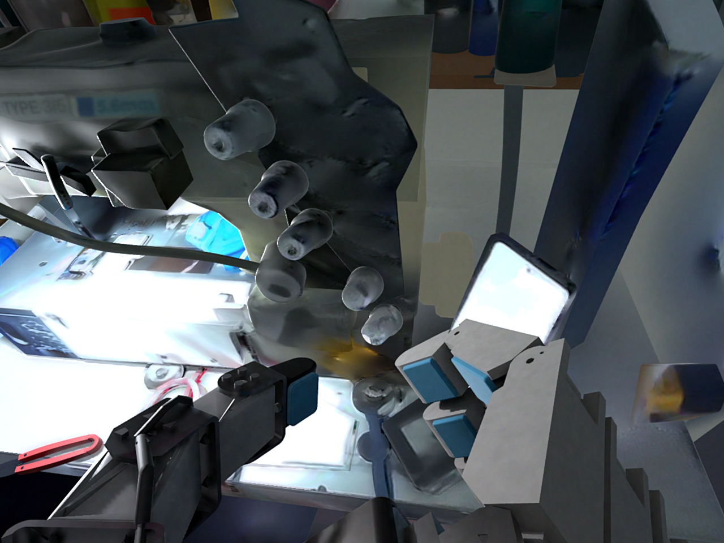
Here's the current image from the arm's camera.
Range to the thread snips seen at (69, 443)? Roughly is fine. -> The thread snips seen at (69, 443) sits about 40 cm away.
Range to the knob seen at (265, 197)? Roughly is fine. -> The knob seen at (265, 197) sits about 22 cm away.
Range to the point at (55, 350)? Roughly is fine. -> The point at (55, 350) sits about 46 cm away.
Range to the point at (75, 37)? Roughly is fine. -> The point at (75, 37) sits about 30 cm away.
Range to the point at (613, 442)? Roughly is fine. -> The point at (613, 442) sits about 13 cm away.
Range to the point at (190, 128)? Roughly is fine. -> The point at (190, 128) sits about 27 cm away.
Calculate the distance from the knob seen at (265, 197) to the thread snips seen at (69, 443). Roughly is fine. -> Roughly 36 cm in a straight line.
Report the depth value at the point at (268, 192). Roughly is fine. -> 22 cm.
